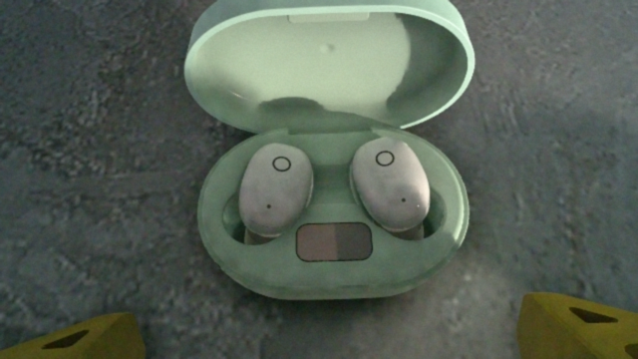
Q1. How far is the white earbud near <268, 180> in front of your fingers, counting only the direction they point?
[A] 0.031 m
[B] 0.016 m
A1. B

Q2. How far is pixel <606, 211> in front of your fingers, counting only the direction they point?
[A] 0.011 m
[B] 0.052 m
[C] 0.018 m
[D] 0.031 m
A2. D

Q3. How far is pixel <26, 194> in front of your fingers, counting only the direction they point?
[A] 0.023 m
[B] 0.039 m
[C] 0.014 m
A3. B

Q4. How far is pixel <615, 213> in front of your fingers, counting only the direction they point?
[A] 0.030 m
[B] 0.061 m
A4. A

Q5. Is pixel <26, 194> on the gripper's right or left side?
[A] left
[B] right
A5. A

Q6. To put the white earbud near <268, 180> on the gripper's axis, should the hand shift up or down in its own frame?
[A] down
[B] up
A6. B

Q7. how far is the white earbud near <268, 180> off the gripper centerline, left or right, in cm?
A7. 1.2 cm to the left

